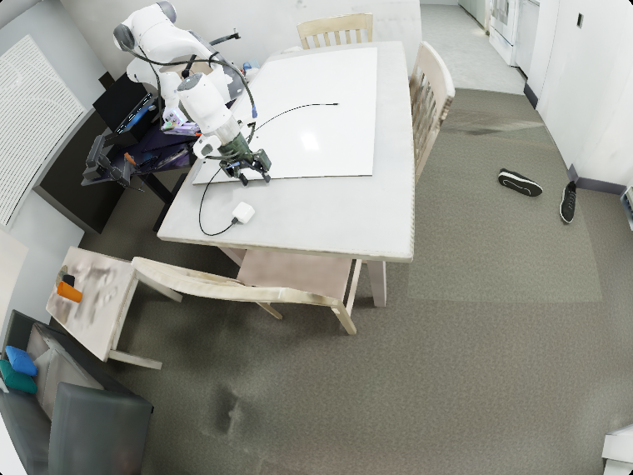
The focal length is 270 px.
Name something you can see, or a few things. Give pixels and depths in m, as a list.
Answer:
- black box [125,140]: 1.264 m
- shoe [567,198]: 1.128 m
- chair [326,275]: 0.897 m

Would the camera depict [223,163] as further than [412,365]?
No

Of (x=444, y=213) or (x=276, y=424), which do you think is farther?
(x=444, y=213)

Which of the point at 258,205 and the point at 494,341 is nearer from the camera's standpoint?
the point at 258,205

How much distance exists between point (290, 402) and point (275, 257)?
0.707 metres

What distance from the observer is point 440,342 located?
3.547 feet

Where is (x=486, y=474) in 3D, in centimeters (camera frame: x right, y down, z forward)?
(75.0, 104.1, 69.1)

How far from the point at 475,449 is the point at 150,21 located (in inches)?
74.62

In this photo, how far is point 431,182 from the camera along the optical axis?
1.522m

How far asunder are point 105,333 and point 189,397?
1.880 feet

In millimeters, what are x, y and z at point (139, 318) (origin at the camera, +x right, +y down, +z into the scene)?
(-1230, 565, 1547)

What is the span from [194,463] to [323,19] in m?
2.542

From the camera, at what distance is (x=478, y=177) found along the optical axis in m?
1.452

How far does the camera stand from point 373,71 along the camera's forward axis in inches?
37.20

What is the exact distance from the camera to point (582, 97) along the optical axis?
0.943m

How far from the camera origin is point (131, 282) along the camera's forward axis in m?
1.146

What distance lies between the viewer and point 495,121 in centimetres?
165.5

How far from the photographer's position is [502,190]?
1.366m
